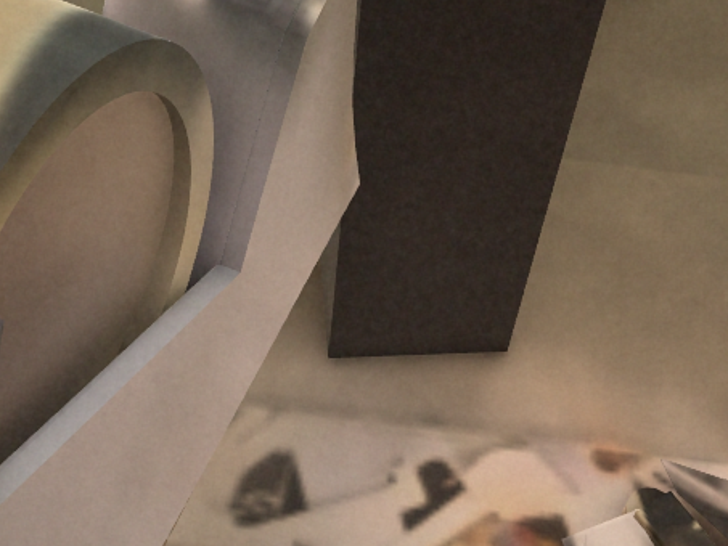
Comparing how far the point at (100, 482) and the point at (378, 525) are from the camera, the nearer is the point at (100, 482).
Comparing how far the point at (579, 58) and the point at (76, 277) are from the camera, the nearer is the point at (76, 277).
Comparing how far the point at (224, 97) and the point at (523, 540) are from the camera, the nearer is the point at (224, 97).
